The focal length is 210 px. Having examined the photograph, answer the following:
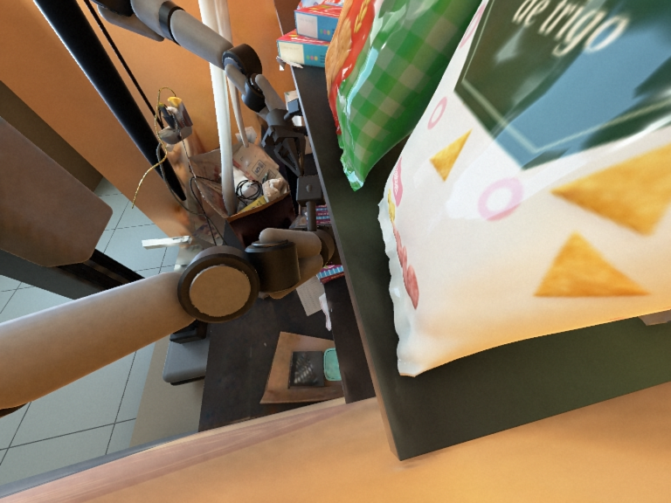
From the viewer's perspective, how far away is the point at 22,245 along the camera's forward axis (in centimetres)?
38.1

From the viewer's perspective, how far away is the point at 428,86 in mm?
110

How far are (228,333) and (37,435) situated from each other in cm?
117.2

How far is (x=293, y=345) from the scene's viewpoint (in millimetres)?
799

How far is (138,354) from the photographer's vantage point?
1.199 m

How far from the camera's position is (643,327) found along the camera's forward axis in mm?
116

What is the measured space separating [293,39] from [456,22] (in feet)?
1.136

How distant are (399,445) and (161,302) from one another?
0.188m

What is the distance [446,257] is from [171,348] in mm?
1378

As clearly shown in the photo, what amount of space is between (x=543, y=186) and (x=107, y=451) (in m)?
1.736

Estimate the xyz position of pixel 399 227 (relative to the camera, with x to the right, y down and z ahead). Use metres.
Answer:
(0.027, -0.010, 0.088)

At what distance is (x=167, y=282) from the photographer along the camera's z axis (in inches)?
6.84

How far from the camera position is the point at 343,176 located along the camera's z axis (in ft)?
0.601

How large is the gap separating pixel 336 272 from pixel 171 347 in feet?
3.515

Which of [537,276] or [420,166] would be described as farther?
[420,166]

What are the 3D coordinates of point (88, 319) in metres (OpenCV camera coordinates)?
(-0.177, 0.048, 0.149)

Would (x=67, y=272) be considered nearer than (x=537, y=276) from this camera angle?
No

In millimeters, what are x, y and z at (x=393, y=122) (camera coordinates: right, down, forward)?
(36, -80, 129)

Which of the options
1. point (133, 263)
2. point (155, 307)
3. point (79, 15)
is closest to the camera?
point (155, 307)

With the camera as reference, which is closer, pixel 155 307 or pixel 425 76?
pixel 425 76

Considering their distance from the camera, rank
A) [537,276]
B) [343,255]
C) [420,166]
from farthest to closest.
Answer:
[343,255] > [420,166] > [537,276]

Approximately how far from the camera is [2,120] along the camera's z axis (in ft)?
1.150

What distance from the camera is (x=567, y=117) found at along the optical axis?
1.45 inches
